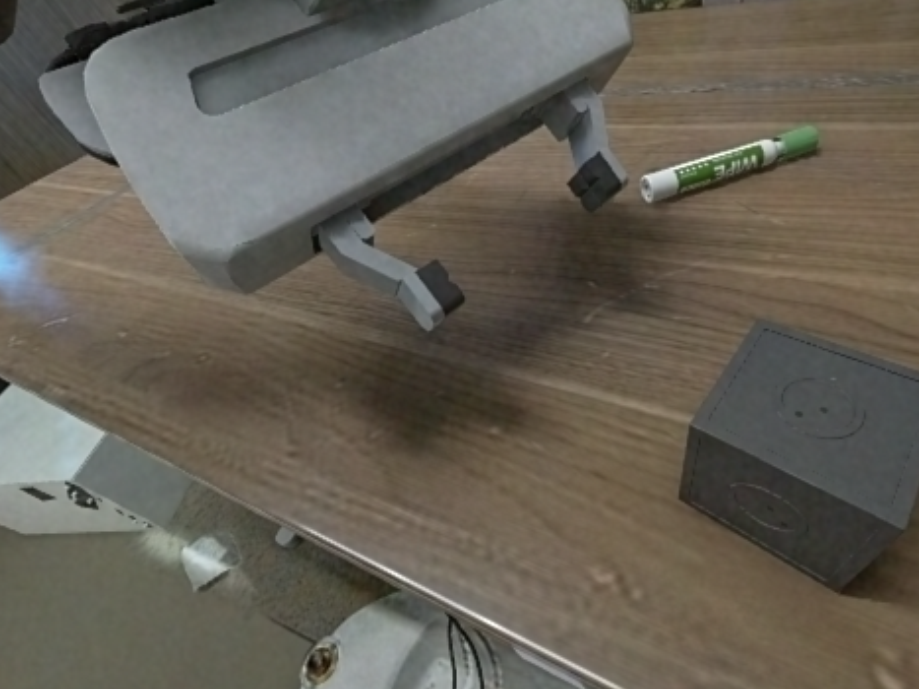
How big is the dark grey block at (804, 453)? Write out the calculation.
Real size ≈ 7.4 cm
Opposite edges: (771, 554), (841, 344)
Size in pixels = √((841 − 771)² + (554 − 344)²) = 221 px
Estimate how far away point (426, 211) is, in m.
0.370
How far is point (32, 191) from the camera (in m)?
0.597
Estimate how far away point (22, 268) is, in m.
0.441
